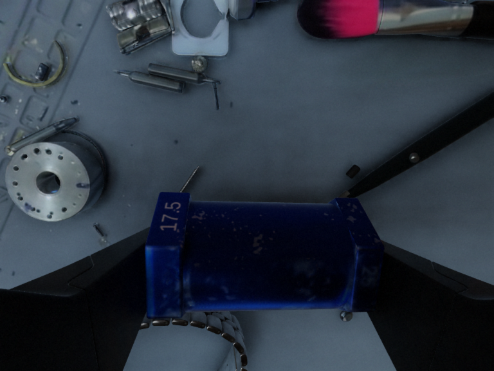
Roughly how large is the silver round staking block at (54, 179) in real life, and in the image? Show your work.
Physical size ≈ 3.2 cm
Opposite edges: (54, 141), (54, 221)
Size in pixels = 221 - 141 = 80 px
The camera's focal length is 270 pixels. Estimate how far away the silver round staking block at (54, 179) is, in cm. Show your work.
Distance = focal length · physical size / size in pixels = 270 · 3.2 / 80 = 10.8 cm
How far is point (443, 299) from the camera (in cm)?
6.4
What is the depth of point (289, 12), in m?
0.116
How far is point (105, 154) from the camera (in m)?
0.120
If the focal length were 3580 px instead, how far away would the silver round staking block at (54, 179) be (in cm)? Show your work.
Distance = focal length · physical size / size in pixels = 3580 · 3.2 / 80 = 143.2 cm
